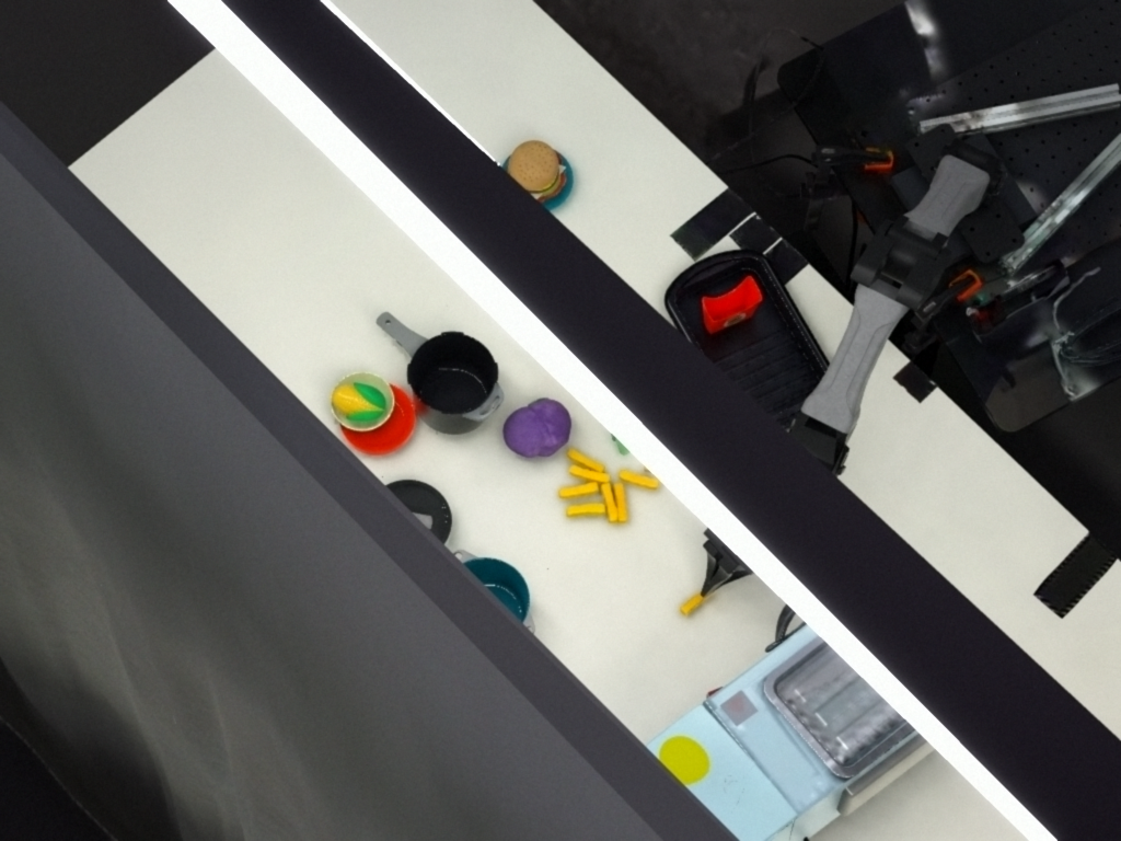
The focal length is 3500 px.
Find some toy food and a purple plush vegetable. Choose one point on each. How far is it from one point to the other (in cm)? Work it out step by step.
Toy food: pixel (356, 406), depth ≈ 445.8 cm
Purple plush vegetable: pixel (549, 433), depth ≈ 445.0 cm
Offset across the image ≈ 24.8 cm
Depth offset = 445.8 − 445.0 = 0.8 cm
Distance = √(offset across the image² + depth offset²) = √(24.8² + 0.8²) = 24.8 cm
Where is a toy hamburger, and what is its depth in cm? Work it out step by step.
Location: (535, 169)
Opposite edges: (516, 146), (551, 181)
Size in the image = √((551 − 516)² + (181 − 146)²) = 49 px
True size ≈ 6.5 cm
Depth = focal length × true size / size in the image = 3500 × 6.5 / 49 = 464.3 cm
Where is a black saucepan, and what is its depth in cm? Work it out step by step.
Location: (448, 402)
Opposite edges: (407, 381), (484, 346)
Size in the image = √((484 − 407)² + (381 − 346)²) = 85 px
True size ≈ 11.1 cm
Depth = focal length × true size / size in the image = 3500 × 11.1 / 85 = 457.1 cm
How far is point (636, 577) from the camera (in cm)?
443.9
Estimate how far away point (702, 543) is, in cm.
445.8
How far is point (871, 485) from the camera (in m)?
4.49
